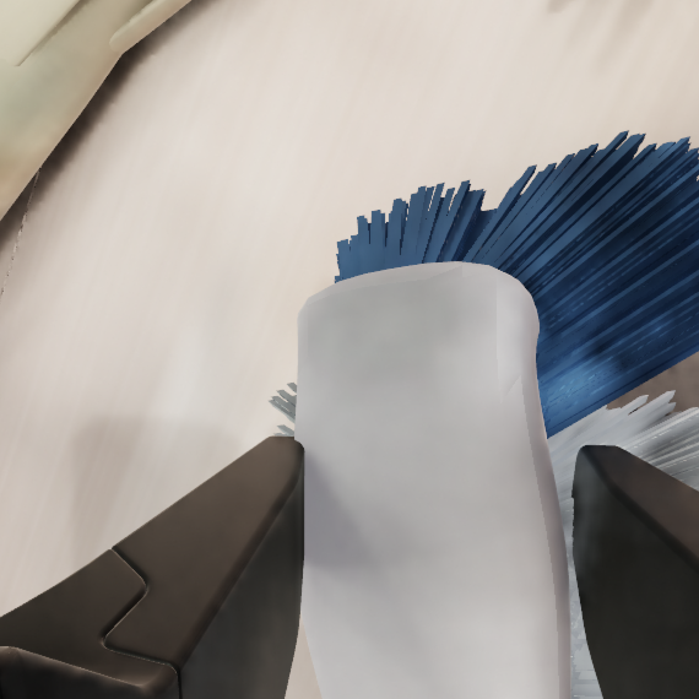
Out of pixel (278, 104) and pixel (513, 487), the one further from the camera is pixel (278, 104).
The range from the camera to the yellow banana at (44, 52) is 7.9 inches.
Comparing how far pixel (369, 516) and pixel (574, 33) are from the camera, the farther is pixel (574, 33).
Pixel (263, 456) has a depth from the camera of 4.0 inches.
